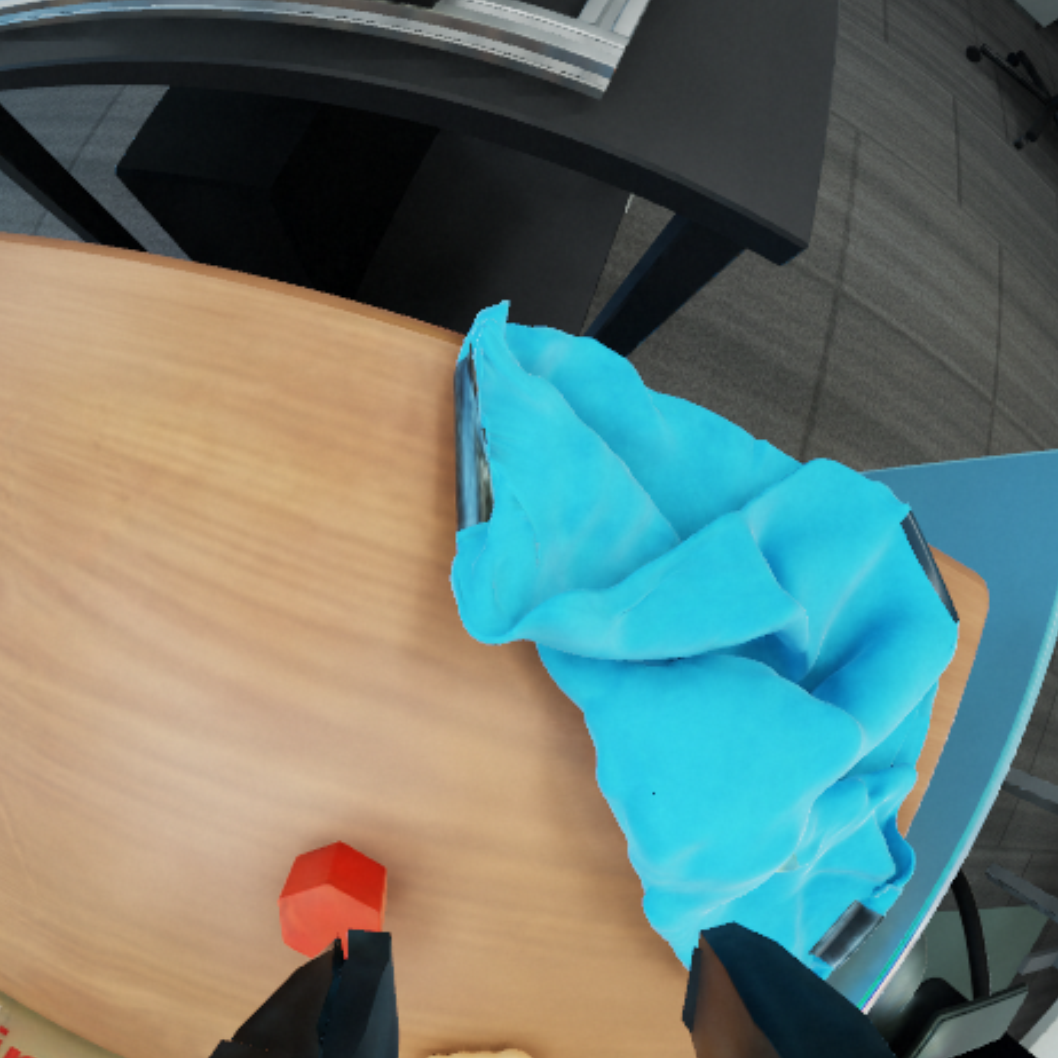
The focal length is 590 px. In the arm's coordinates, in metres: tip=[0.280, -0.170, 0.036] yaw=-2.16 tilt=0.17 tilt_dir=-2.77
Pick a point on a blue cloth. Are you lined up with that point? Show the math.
Blue cloth: pixel (656, 582)
Going straight down, the gripper lands at: (496, 785)
Offset right in the image: about 0.038 m
Offset up in the image: about 0.066 m
Image right, in the arm's axes = (cos(yaw), sin(yaw)) = (cos(-2.16), sin(-2.16)) = (-0.556, -0.831)
Image up, in the arm's axes = (-sin(yaw), cos(yaw)) = (0.831, -0.556)
Move = offset right * image right + offset up * image up = 0.038 * (-0.556, -0.831) + 0.066 * (0.831, -0.556) = (0.034, -0.068) m
New position = tip + move = (0.280, -0.170) + (0.034, -0.068) = (0.314, -0.238) m
Distance to move = sqrt(0.034^2 + (-0.068)^2) = 0.076 m
Lined up (within 0.02 m)? 0.076 >= 0.02, so no
